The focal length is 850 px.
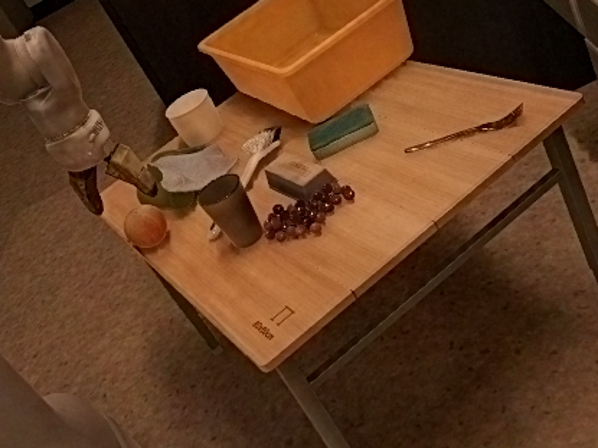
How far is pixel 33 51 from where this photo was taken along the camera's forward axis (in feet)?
3.956

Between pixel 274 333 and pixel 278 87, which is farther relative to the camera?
pixel 278 87

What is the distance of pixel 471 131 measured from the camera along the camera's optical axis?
4.110 feet

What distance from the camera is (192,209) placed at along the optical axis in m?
1.484

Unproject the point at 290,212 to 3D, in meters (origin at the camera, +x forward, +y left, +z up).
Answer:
(1.305, 0.013, 0.018)

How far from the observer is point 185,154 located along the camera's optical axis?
1558 millimetres

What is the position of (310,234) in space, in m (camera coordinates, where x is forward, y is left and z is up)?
(1.248, -0.017, -0.015)

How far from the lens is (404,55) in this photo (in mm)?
1539

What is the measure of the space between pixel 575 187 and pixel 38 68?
81.7cm

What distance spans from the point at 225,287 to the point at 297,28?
78.2cm

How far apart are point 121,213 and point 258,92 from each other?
0.354 meters

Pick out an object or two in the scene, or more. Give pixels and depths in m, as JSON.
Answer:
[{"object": "apple", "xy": [141, 226], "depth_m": 1.405}, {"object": "orange plastic bin", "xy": [301, 41], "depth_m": 1.835}, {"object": "dark cup", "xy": [238, 209], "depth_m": 1.256}, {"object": "white round tub", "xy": [192, 118], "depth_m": 1.642}, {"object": "dark red grapes", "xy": [293, 213], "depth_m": 1.257}]

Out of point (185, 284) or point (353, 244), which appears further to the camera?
point (185, 284)

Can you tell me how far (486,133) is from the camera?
4.074 feet

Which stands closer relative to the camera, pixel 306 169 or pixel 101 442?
pixel 306 169

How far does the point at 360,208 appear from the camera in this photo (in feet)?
4.068

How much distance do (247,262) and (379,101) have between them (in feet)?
1.323

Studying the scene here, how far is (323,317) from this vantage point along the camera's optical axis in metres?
1.085
